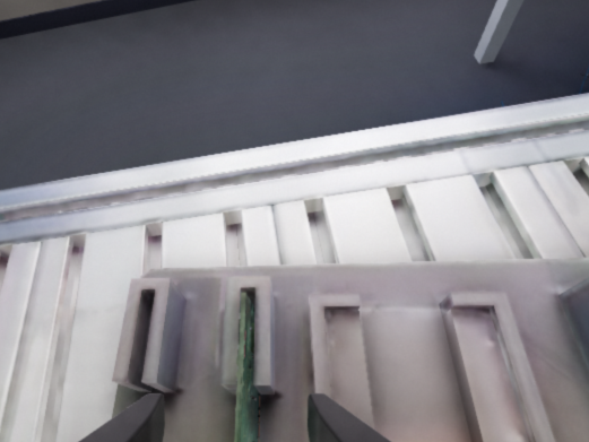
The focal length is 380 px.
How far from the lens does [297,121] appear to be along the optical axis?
4.408 ft

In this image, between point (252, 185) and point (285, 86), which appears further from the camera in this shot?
point (285, 86)

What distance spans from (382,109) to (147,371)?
4.463ft

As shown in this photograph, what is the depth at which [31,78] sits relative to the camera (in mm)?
1535

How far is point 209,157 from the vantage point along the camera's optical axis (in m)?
0.20

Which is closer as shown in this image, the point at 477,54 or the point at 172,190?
the point at 172,190

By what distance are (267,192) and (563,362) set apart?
0.13 metres

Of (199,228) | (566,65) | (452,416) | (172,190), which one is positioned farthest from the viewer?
(566,65)

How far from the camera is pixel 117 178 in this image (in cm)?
19.5

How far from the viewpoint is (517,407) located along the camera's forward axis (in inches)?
4.96

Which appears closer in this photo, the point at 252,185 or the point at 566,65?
the point at 252,185

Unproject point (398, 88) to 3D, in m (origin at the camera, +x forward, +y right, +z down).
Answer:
(1.406, 0.357, -0.474)

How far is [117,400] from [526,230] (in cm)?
17.9

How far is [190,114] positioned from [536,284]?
1.39 meters

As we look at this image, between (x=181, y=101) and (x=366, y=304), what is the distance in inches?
56.87

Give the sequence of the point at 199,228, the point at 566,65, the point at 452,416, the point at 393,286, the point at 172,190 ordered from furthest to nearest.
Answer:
the point at 566,65
the point at 172,190
the point at 199,228
the point at 393,286
the point at 452,416

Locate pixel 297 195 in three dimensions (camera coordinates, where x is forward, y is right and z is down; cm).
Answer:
(18.7, 0.0, -1.3)

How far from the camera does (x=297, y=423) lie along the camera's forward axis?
0.431 feet

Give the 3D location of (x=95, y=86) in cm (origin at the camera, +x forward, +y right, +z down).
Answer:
(148.7, -84.8, -57.4)

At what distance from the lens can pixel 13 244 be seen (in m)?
0.18

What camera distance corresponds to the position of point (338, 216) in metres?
0.18

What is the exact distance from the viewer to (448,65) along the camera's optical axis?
4.783 feet

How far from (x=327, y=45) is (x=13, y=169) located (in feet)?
4.31
